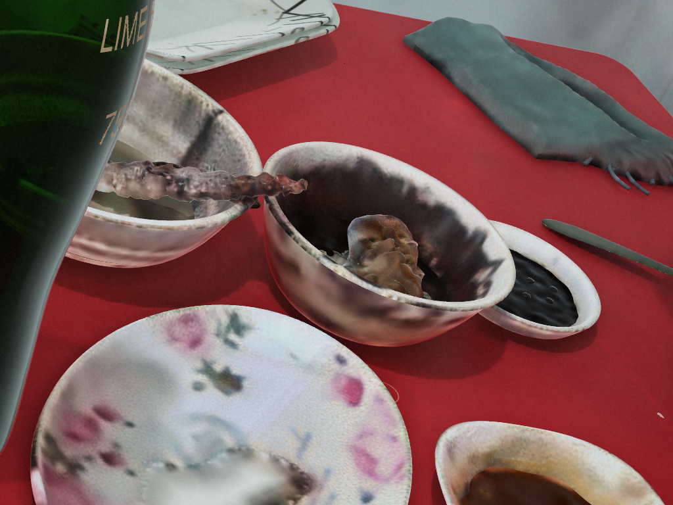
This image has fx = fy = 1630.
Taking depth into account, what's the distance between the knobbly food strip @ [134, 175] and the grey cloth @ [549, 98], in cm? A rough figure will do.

Roughly 39 cm.

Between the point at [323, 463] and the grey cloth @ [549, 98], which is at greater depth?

The grey cloth @ [549, 98] sits farther back.

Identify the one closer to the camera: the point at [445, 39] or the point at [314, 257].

The point at [314, 257] is nearer the lens.

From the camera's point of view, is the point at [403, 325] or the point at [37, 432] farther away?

Farther: the point at [403, 325]

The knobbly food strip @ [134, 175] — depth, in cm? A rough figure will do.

Its depth is about 72 cm.

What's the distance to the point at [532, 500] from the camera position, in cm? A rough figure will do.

I'd estimate 68 cm.

